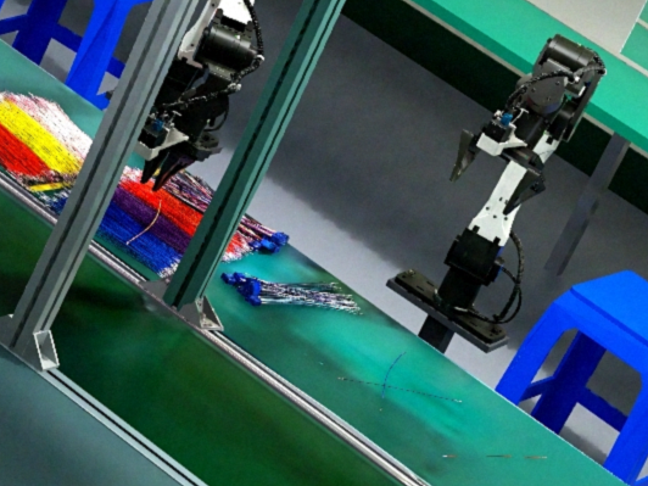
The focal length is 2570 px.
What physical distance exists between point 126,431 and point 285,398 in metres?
0.361

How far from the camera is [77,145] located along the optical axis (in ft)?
13.813

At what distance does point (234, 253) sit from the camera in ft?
13.469

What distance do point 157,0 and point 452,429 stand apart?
922 millimetres

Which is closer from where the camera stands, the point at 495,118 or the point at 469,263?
the point at 495,118

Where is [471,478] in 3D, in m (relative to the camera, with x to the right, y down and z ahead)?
(0.217, 0.345, 3.771)

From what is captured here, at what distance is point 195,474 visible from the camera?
3.434m

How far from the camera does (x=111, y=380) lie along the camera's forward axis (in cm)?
356.8

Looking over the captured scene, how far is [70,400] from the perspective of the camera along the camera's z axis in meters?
3.464

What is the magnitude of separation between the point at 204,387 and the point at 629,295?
1974 mm

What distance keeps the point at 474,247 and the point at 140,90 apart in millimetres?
969

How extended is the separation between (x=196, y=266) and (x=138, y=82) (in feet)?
1.768

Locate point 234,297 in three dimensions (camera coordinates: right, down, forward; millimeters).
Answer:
(-139, 85, 3974)

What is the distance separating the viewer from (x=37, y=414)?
3391 mm

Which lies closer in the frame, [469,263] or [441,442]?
[441,442]

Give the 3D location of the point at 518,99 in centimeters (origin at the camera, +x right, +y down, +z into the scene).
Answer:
(29.0, -21.5, 383.7)

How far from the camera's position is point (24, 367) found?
3.492m

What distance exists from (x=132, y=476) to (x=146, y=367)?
1.058 ft

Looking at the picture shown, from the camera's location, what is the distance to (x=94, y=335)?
3.666m

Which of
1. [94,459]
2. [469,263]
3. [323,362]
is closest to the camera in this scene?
[94,459]

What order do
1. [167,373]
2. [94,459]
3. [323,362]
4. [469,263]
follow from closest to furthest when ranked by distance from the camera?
[94,459]
[167,373]
[323,362]
[469,263]

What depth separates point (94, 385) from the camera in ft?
11.596

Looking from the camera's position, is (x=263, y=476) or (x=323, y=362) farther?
(x=323, y=362)
